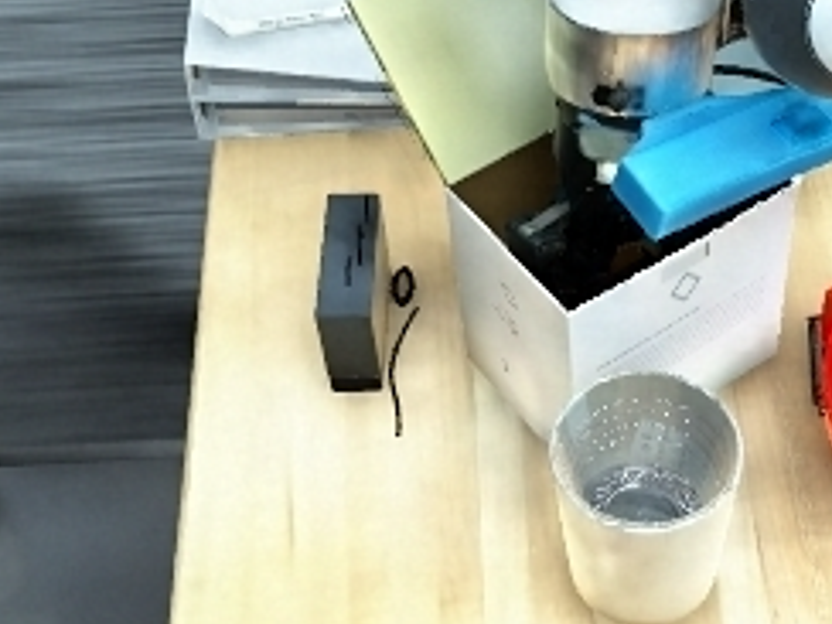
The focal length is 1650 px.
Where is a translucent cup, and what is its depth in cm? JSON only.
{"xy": [639, 424], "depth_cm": 88.4}
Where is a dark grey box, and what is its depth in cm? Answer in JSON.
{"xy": [352, 332], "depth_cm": 95.5}
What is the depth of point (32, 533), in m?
2.088
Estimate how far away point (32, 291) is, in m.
2.347
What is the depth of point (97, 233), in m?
2.420
